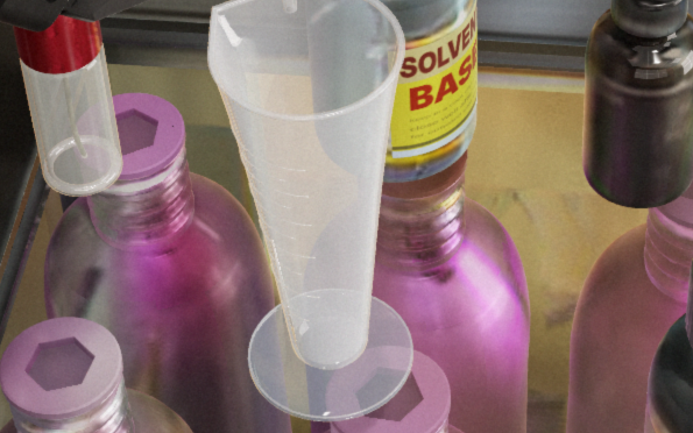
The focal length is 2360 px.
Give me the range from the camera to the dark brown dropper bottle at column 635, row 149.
693 mm

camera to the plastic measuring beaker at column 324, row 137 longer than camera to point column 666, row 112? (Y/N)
N

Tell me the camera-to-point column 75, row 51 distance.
682 mm

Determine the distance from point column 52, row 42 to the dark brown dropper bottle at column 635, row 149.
172 mm

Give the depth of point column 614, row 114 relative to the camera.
686 mm

